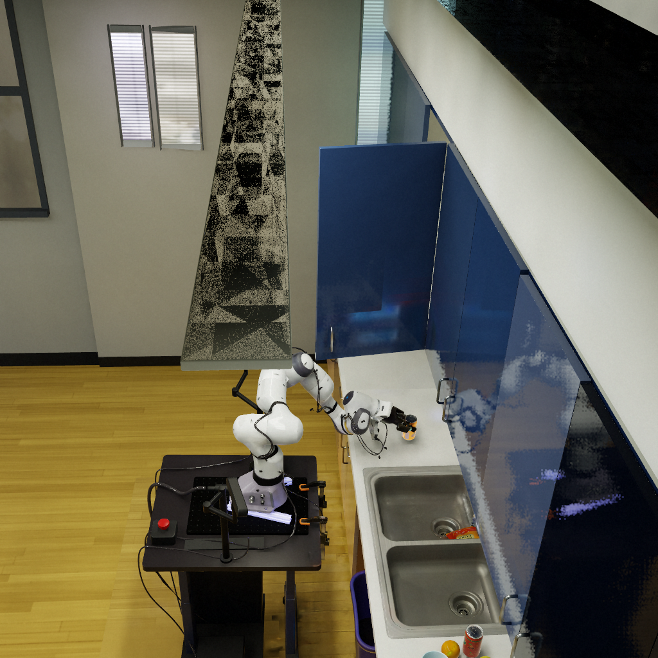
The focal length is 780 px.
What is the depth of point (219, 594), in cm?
340.3
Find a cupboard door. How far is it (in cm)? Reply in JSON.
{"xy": [361, 302], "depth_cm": 288.3}
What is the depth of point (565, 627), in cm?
158.6
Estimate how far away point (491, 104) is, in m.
2.17
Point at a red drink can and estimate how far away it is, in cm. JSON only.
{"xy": [470, 646], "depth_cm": 252.5}
